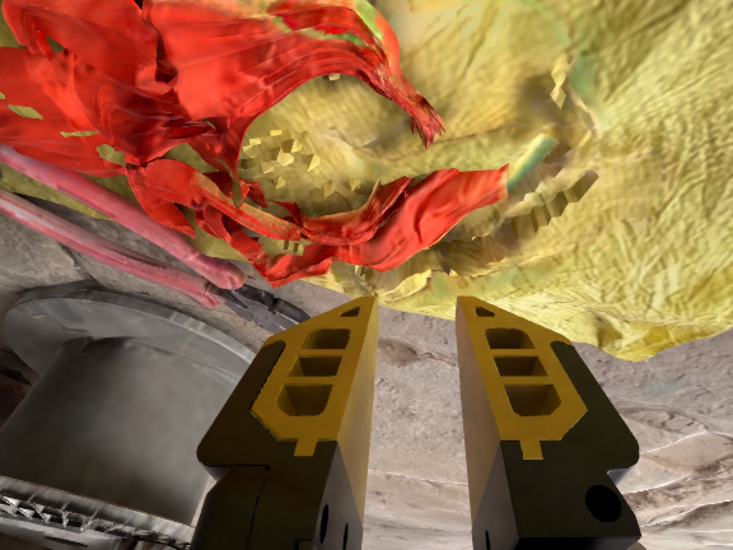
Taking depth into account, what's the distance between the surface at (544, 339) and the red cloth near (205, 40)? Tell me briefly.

About 13.6 cm, straight-line.

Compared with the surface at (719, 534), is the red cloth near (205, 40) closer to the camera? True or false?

true

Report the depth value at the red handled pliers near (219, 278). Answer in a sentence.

The depth is 28.1 cm.

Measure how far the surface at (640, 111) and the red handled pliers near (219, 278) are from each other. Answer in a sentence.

I'd say 23.6 cm.

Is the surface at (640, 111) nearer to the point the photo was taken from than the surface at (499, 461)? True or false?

false

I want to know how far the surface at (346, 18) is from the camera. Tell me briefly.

About 13.5 cm.

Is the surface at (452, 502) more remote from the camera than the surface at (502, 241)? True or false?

true

